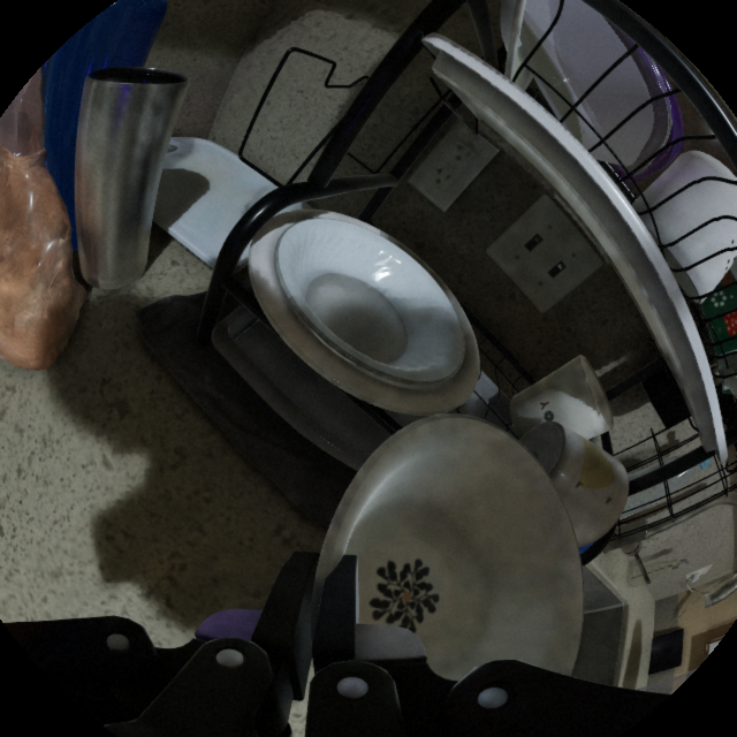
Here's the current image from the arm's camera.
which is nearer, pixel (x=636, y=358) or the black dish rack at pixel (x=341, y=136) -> black dish rack at pixel (x=341, y=136)
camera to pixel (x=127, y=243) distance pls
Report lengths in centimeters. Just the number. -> 18.4
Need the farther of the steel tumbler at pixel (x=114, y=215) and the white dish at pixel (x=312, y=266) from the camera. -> white dish
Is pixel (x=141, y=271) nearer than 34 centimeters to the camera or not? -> yes
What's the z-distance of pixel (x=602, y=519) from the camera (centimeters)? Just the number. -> 19.4
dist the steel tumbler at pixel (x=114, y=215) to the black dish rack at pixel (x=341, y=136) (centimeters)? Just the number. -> 17.8
